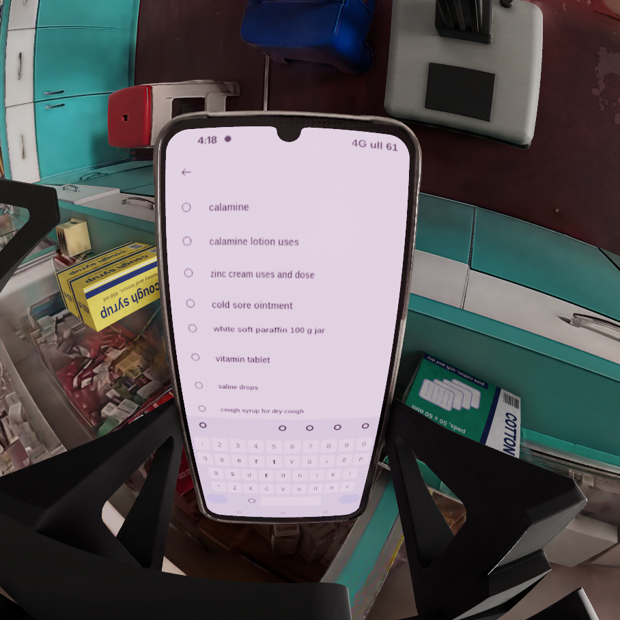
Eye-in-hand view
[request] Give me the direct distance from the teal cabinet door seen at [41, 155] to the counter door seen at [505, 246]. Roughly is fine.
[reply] roughly 210 centimeters
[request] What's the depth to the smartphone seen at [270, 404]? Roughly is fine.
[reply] roughly 11 centimeters
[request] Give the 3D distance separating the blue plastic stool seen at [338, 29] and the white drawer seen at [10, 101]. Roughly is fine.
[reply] roughly 162 centimeters
